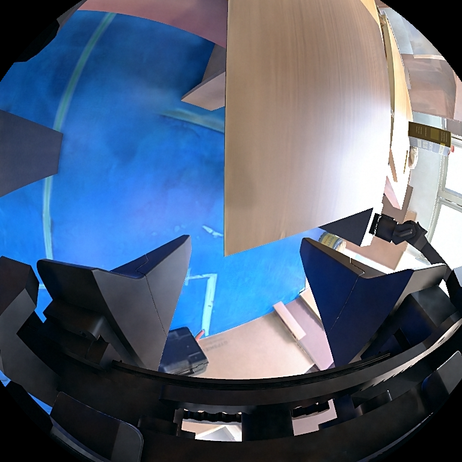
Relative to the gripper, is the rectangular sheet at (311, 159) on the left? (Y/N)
N
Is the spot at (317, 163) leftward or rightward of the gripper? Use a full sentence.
From the hand's current position, the spot at (317, 163) is to the right.
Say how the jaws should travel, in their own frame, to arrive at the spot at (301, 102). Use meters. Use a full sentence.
The TCP reaches the spot at (301, 102) after a tool-frame translation of 0.04 meters to the right, 0.09 meters up and 0.05 meters forward.
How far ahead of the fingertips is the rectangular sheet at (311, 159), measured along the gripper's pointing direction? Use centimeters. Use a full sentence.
Looking down the gripper's axis, the fingertips are behind the rectangular sheet at (311, 159) by 6 centimeters.
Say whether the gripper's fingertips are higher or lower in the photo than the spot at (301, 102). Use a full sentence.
The gripper's fingertips are lower in the photo.
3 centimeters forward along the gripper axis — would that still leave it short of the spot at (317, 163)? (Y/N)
Y
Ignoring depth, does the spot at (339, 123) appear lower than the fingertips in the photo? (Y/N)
N.
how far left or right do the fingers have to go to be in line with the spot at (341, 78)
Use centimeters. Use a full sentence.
With respect to the gripper tips, the lateral displacement of the spot at (341, 78) is 10 centimeters to the right.
